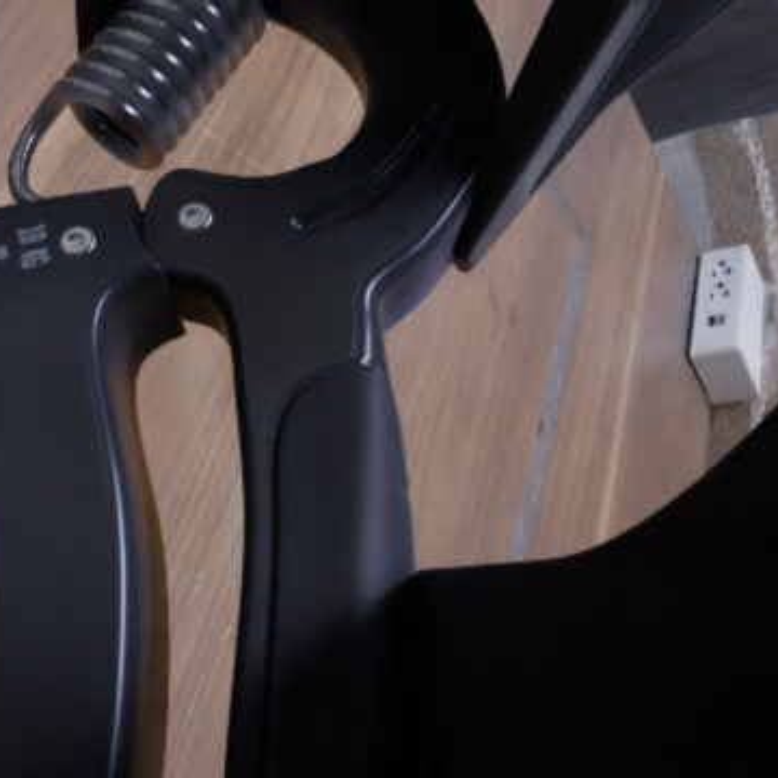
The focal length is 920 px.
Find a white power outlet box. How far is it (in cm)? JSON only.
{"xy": [725, 366], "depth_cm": 82.1}
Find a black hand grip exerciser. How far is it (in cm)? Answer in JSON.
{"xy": [46, 364], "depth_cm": 10.0}
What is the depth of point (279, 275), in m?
0.105
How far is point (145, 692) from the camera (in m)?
0.093
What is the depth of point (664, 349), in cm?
79.2
